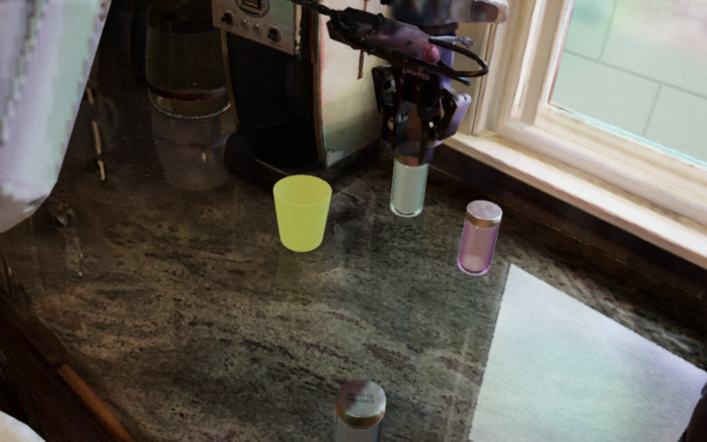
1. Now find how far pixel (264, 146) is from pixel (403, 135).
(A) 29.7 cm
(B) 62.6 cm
A
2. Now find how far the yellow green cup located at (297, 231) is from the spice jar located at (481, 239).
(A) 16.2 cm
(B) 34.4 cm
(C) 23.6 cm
C
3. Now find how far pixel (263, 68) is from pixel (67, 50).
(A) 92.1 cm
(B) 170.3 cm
A
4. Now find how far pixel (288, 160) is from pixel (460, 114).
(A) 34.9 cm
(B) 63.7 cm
A
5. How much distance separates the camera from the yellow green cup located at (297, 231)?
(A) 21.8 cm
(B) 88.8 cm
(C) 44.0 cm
B
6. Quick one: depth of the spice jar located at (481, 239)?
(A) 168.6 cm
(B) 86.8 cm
B
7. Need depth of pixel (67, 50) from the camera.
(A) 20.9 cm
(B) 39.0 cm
A
